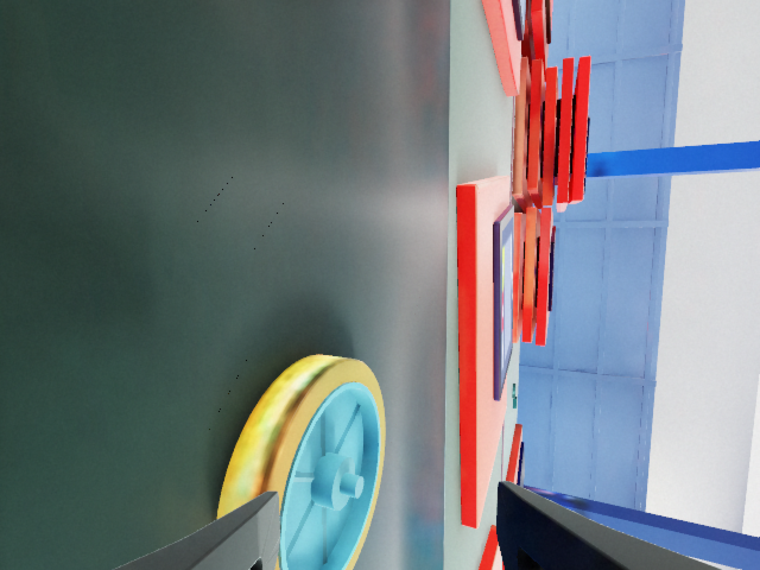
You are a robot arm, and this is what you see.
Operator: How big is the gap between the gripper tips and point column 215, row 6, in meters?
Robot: The gap from the gripper tips to point column 215, row 6 is around 0.146 meters.
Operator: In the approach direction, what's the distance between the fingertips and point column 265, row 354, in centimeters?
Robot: Ignoring sideways offset, point column 265, row 354 is ahead of the fingertips along the gripper's axis by 5.1 centimeters.
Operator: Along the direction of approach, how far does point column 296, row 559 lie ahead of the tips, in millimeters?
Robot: In the pointing direction, the distance still to close between the jaws and point column 296, row 559 is 47 millimeters.
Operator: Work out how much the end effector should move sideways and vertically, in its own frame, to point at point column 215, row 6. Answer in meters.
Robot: The sideways and vertical offset from the gripper's axis to point column 215, row 6 is 0.050 meters left and 0.132 meters up.
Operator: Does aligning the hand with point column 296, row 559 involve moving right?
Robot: no
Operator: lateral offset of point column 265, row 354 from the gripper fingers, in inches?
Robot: The TCP must translate sideways to align with point column 265, row 354, by 1.7 inches left.
